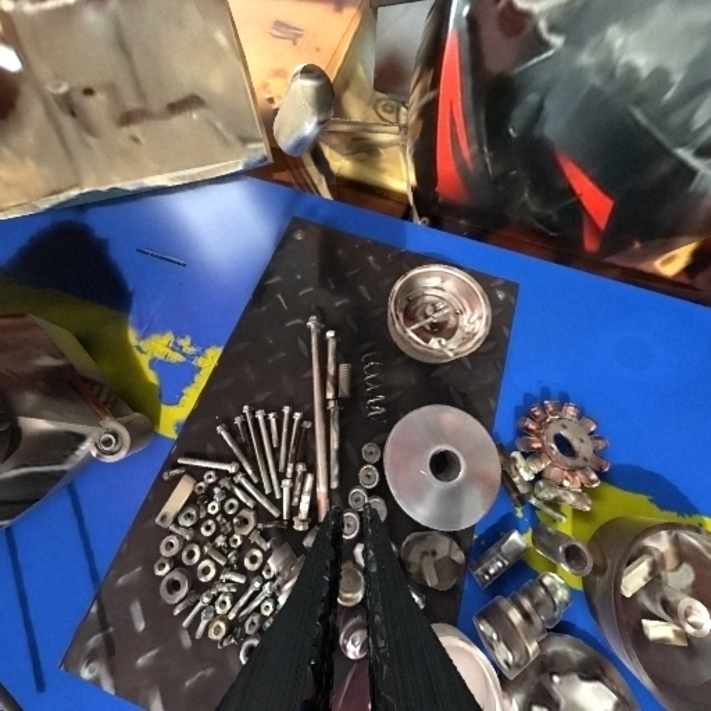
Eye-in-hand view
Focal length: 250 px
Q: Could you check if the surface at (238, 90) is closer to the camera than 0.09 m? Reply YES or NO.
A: NO
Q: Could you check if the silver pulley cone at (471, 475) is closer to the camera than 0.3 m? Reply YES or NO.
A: YES
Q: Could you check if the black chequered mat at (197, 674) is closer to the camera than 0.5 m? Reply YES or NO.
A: YES
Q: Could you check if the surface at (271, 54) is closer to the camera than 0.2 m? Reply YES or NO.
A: NO
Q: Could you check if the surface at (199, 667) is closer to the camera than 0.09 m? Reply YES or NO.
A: NO
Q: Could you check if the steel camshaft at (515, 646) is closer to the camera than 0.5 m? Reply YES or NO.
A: YES
